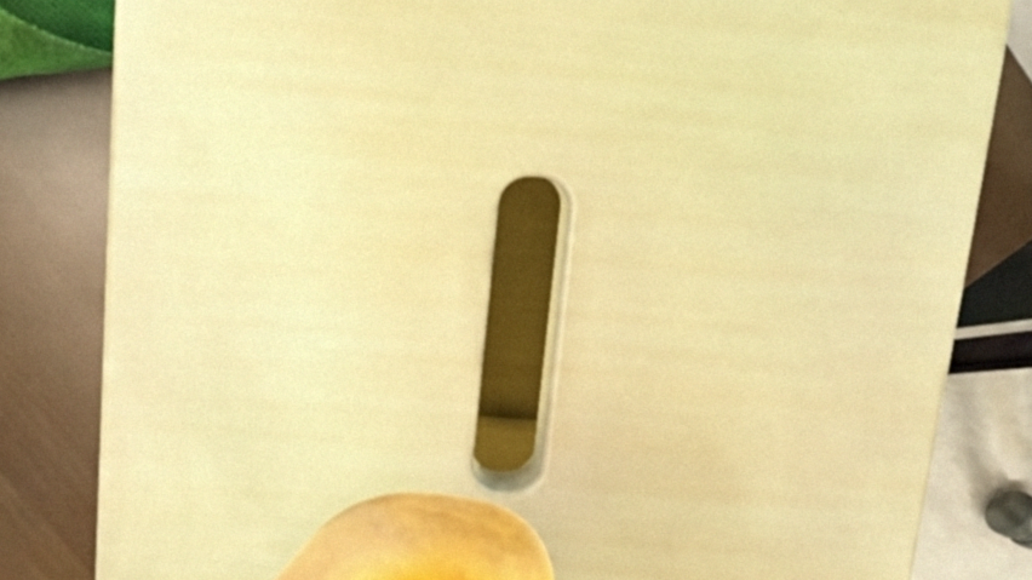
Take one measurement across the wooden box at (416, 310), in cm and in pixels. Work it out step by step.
Real size ≈ 15.0 cm
Endpoints: (105, 281), (949, 360)
Size in pixels = √((949 - 105)² + (360 - 281)²) = 848 px
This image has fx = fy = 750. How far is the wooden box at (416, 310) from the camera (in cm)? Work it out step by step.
Distance from the camera = focal length × real size / size in pixels = 750 × 15.0 / 848 = 13.3 cm
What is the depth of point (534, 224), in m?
0.228
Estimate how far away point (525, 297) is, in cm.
23.1
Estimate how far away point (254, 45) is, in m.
0.126
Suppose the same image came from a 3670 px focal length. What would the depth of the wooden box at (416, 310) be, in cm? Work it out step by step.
Distance from the camera = focal length × real size / size in pixels = 3670 × 15.0 / 848 = 64.9 cm
